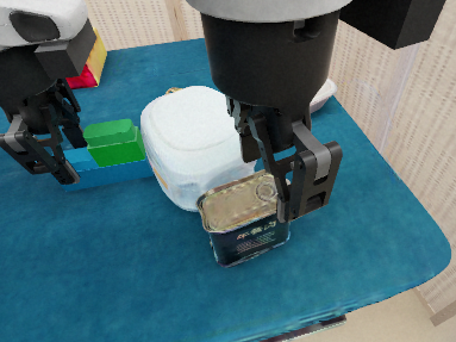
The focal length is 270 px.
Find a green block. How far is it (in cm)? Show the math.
Position in the image: (107, 135)
Endpoints: (110, 121), (118, 164)
Span in pixels = √((118 − 110)² + (164 − 121)²) = 44 px
Real span ≈ 5.8 cm
Distance from the camera = focal length × real span ÷ span in pixels = 270 × 5.8 ÷ 44 = 35.6 cm
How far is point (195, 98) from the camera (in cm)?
36.8
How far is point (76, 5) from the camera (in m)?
0.249
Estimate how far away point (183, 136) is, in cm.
31.7
